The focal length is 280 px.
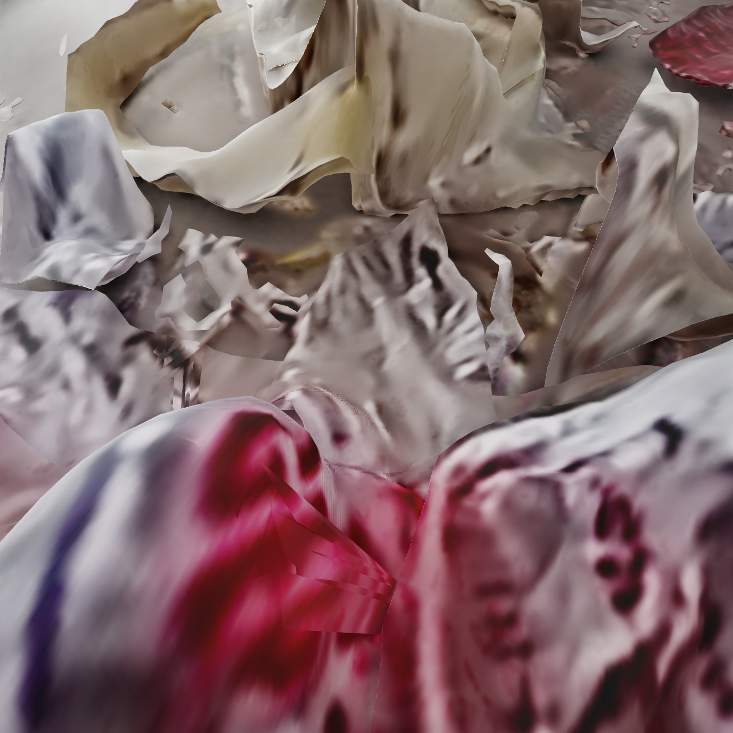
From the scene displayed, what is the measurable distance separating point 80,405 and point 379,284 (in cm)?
15.9

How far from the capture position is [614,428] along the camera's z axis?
0.089 metres

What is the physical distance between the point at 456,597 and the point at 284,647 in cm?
4.4

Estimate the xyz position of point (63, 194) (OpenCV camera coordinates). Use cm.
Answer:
(-16.7, -9.5, 15.4)

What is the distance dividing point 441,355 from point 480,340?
0.063 feet

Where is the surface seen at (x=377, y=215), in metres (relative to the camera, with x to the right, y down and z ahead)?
(0.007, -0.089, 0.164)

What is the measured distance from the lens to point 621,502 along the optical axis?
0.077 meters

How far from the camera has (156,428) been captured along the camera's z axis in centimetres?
4.5

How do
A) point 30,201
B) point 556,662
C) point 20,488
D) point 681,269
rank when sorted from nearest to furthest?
point 556,662 → point 681,269 → point 20,488 → point 30,201

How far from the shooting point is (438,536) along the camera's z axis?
8.0 centimetres

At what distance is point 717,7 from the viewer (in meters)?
0.181

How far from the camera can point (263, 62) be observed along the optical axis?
0.581 ft

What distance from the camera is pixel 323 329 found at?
14.3 cm

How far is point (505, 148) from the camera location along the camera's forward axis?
0.169 m

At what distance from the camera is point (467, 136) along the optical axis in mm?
162

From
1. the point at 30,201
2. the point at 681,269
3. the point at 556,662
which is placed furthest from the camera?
the point at 30,201

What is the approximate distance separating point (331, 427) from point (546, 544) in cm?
7.0

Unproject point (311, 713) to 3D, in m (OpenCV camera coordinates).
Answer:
(-0.012, 0.077, 0.062)

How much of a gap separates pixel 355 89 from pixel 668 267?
0.147 metres

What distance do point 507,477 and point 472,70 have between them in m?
0.200

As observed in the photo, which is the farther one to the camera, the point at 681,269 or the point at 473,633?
the point at 681,269

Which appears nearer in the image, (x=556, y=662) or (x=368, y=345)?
(x=556, y=662)
